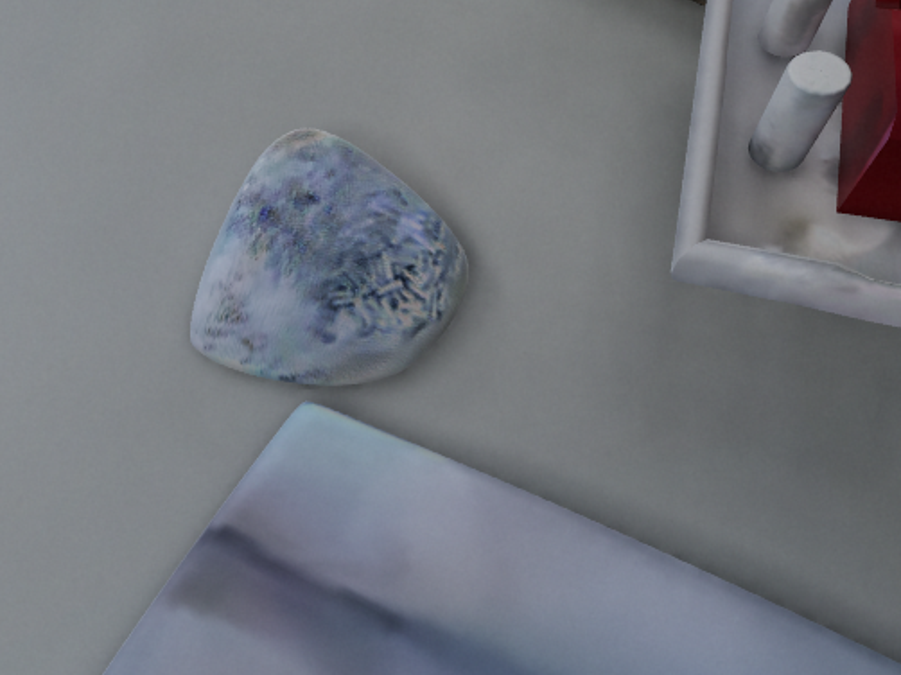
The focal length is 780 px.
**Question:** For my lab report, what is the width of the white cylinder located at (821,88)?
A: 1.8 cm
B: 3.6 cm
C: 7.3 cm
D: 0.9 cm
**Answer:** B: 3.6 cm

**Question:** How far does the camera sit from the white cylinder located at (821,88)?
A: 10.6 cm
B: 17.3 cm
C: 45.8 cm
D: 28.1 cm
**Answer:** C: 45.8 cm

**Question:** The white cylinder located at (821,88): how long?
A: 14.7 cm
B: 8.2 cm
**Answer:** B: 8.2 cm

